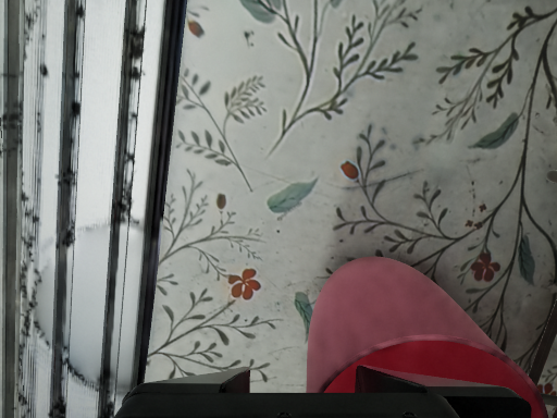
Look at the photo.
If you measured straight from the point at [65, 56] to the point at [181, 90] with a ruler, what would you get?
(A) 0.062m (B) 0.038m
A

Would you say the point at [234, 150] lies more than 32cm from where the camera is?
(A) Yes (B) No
B

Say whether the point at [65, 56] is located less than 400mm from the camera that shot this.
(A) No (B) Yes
B

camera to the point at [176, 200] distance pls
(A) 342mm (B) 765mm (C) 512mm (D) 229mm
D

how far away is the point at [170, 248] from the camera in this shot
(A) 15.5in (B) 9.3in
B

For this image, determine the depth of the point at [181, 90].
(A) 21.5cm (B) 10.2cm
A

